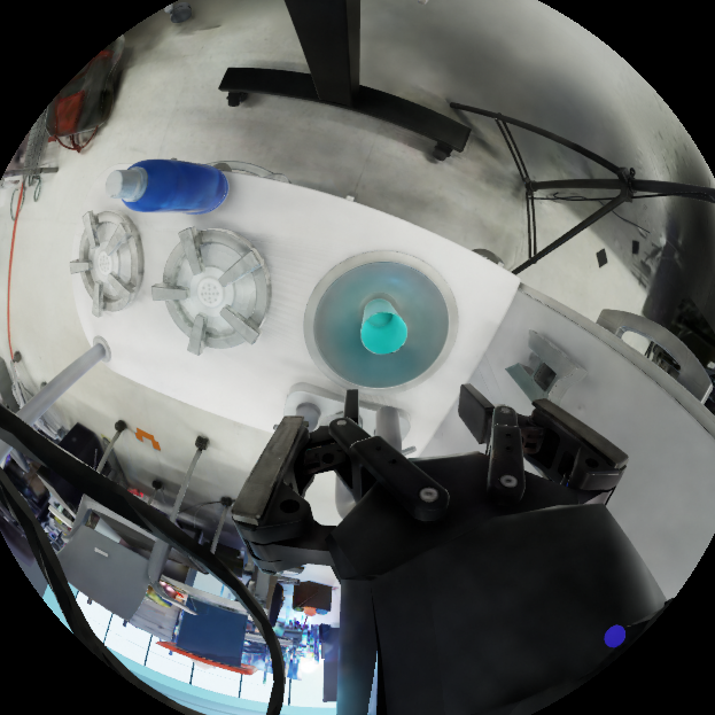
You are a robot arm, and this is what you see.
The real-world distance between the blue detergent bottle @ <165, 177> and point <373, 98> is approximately 55.2 cm.
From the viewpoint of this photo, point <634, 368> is 11.2 cm away.
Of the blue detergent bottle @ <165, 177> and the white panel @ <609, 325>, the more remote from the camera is the white panel.
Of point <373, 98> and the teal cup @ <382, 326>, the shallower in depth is the teal cup @ <382, 326>.
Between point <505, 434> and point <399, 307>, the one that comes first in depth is point <505, 434>.
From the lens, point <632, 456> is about 9.6 cm away.
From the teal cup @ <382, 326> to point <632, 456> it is 29.7 cm.
